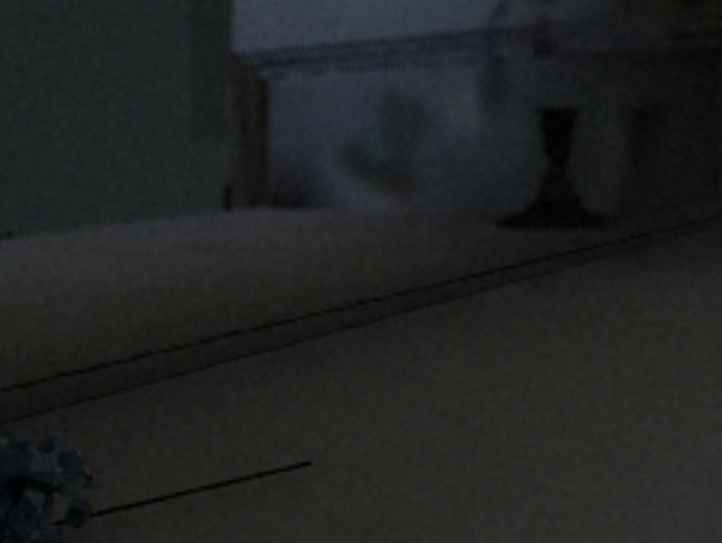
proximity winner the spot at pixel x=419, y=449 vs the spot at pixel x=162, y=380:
spot at pixel x=419, y=449
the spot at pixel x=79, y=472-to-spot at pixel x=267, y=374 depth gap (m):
0.178
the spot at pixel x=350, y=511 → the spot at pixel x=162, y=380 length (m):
0.154
